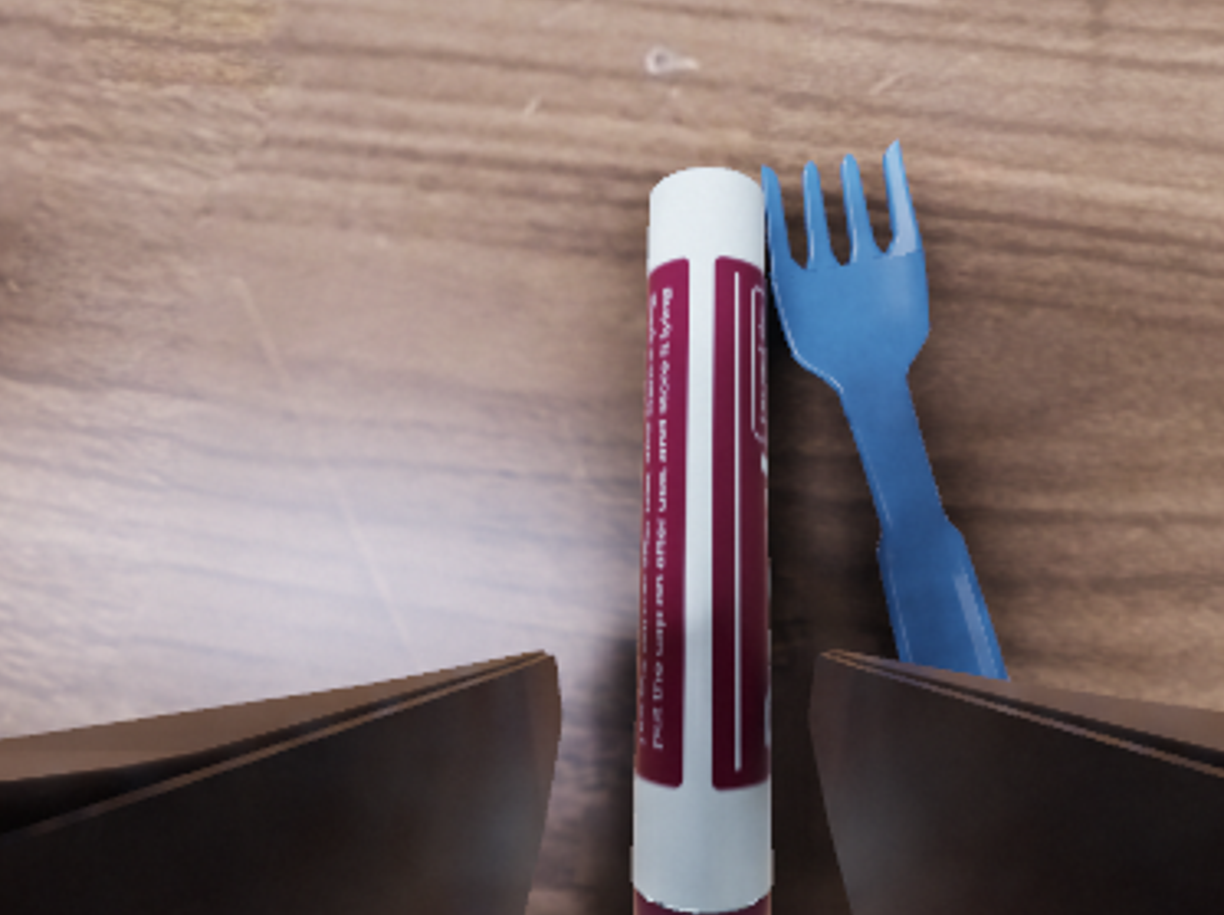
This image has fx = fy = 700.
Prompt: Could you tell me the width of the dark red marker at pixel column 694, row 746?
Response: About 0.6 inches.

Prompt: Okay, and how long is the dark red marker at pixel column 694, row 746?
Response: About 3.6 inches.

